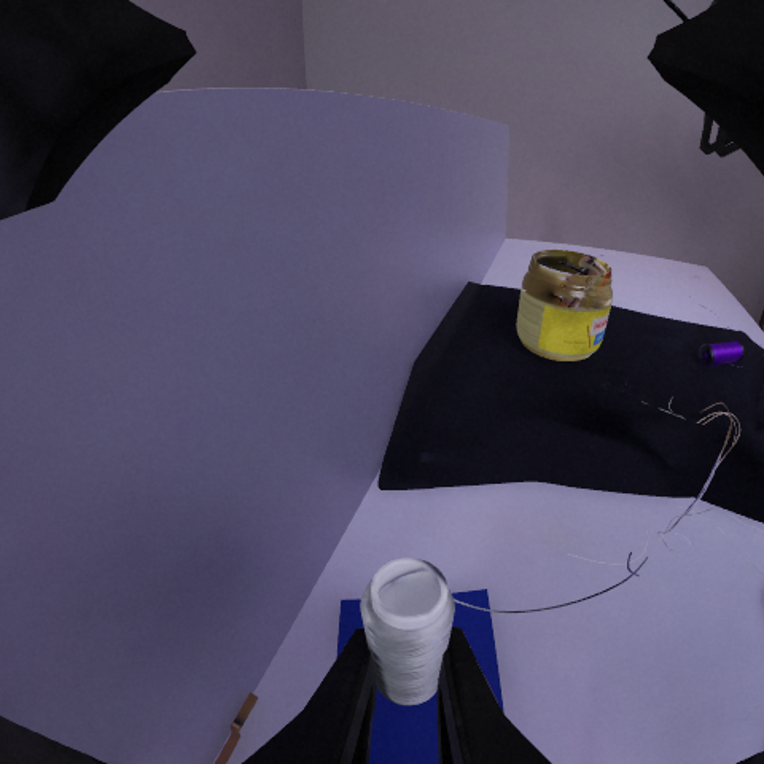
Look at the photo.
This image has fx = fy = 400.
- Is the honey jar at (554, 322) left or right of the robot hand?
- right
- How far are the pincers' tips from the purple thread spool at (720, 349)?
- around 352 mm
- Please estimate the fingertips' distance from the thin brown strips.
- around 89 mm
- Forward distance along the gripper's axis, fingertips to the honey jar at (554, 322)?
- around 218 mm
